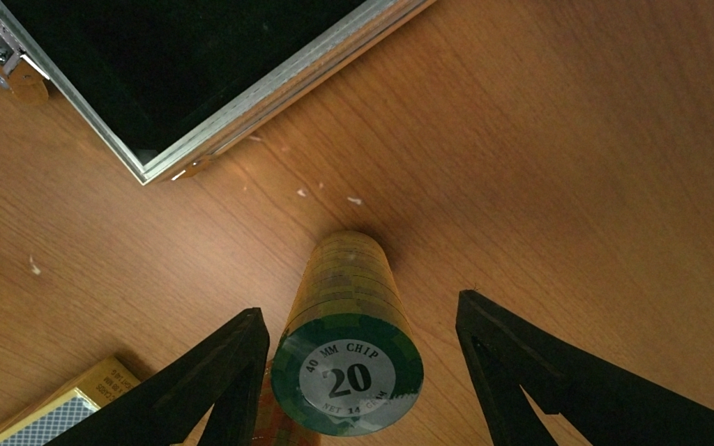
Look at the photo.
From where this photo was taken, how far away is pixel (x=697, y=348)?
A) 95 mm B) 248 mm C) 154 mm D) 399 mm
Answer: C) 154 mm
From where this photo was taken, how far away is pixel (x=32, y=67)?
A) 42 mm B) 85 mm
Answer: B) 85 mm
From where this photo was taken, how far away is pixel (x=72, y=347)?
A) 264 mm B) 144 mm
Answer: B) 144 mm
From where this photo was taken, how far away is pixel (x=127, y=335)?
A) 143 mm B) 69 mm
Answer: A) 143 mm
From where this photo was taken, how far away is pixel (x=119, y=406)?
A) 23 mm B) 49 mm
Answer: B) 49 mm
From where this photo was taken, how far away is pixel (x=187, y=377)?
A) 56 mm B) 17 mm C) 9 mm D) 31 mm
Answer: A) 56 mm
